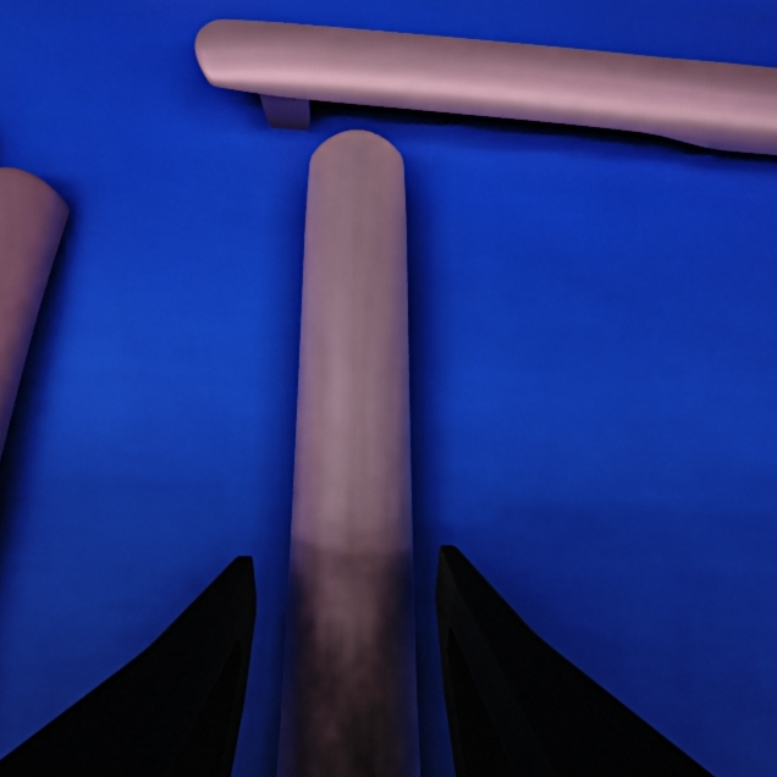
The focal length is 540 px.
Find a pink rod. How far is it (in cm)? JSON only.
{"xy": [340, 620], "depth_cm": 10.7}
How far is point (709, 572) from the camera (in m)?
0.127
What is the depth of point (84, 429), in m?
0.140
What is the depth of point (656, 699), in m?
0.119
